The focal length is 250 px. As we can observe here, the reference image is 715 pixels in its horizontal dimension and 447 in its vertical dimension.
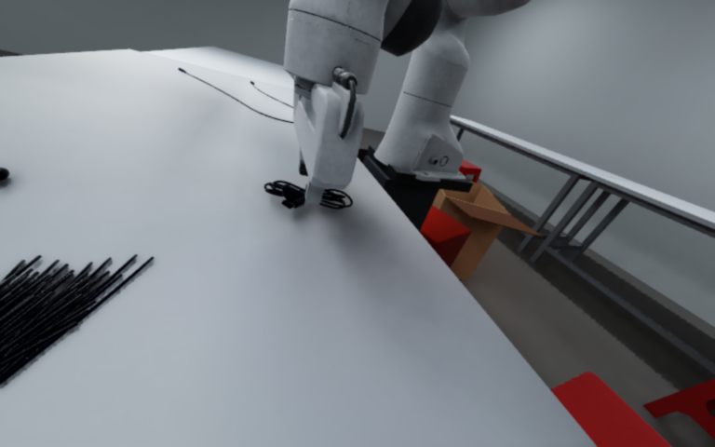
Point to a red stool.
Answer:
(704,400)

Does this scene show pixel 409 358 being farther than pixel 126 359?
Yes

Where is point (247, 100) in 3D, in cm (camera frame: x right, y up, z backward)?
(-35.5, 39.7, -80.3)

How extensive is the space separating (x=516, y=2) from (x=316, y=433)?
0.547 metres

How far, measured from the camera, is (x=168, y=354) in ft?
0.483

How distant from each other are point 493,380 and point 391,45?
36.4 centimetres

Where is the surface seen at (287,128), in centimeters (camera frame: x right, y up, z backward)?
(-17.9, 24.0, -63.5)

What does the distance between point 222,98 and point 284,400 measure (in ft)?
2.740

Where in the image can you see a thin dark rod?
(53, 339)

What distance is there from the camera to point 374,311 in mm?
214

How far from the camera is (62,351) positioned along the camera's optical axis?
0.136 meters

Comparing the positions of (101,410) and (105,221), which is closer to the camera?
(101,410)

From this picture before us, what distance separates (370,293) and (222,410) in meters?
0.132

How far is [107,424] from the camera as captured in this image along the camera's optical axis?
0.117 m

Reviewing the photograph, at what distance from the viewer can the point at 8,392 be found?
0.385ft

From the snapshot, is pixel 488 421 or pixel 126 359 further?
pixel 488 421

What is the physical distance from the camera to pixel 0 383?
11.8cm

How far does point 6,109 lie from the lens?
0.345 m

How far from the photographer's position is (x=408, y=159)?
1.682 ft
